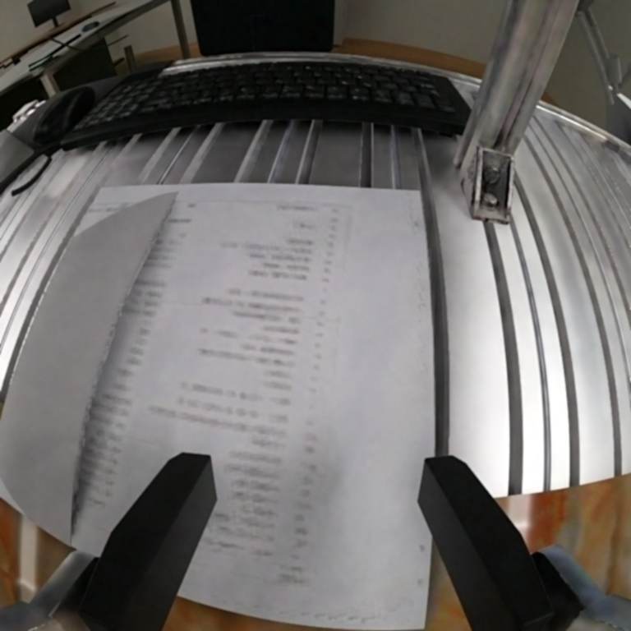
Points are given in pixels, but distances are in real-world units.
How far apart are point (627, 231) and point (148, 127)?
0.428 meters

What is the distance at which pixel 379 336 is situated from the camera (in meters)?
0.142

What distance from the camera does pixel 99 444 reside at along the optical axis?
0.379 ft

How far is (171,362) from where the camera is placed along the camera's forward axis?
5.30 inches

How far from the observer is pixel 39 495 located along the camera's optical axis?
3.82 inches

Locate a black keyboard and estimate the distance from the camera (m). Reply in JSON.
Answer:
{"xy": [113, 117], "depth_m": 0.211}

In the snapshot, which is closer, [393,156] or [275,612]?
[275,612]

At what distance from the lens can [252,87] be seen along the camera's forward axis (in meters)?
0.219

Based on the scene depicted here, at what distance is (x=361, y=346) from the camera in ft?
0.459

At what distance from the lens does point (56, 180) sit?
0.685 feet

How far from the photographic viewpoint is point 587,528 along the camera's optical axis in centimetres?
9.8

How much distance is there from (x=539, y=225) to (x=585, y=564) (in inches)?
8.40

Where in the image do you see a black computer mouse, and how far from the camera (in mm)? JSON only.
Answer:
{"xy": [64, 108], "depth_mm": 225}

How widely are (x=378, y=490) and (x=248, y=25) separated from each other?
1.112 m

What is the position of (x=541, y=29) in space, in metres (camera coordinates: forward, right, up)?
(0.091, 0.118, 0.150)

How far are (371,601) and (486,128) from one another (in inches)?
9.48

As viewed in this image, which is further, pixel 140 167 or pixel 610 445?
pixel 140 167

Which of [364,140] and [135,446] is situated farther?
[364,140]

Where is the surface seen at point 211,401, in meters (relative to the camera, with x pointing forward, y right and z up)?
(0.128, -0.044, -0.036)
